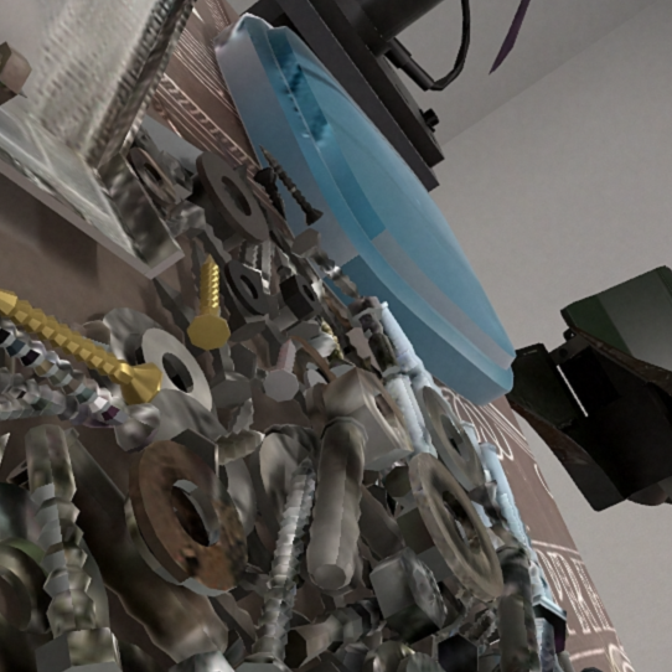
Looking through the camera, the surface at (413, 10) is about 17.9 inches away.
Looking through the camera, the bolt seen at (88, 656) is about 2.7 inches away.
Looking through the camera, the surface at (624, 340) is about 17.1 inches away.
